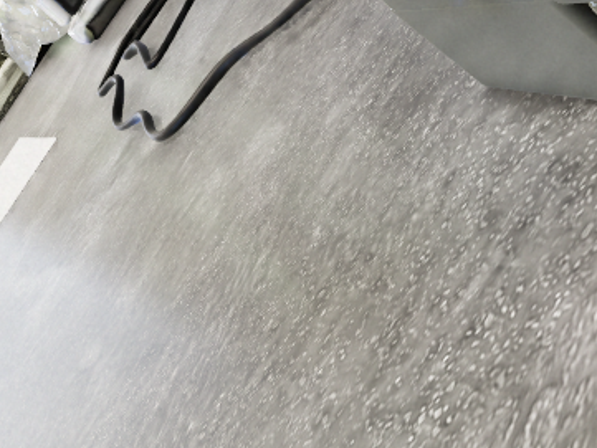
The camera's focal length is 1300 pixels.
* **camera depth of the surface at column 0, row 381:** 700 mm
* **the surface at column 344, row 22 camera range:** 545 mm
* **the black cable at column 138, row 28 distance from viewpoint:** 936 mm
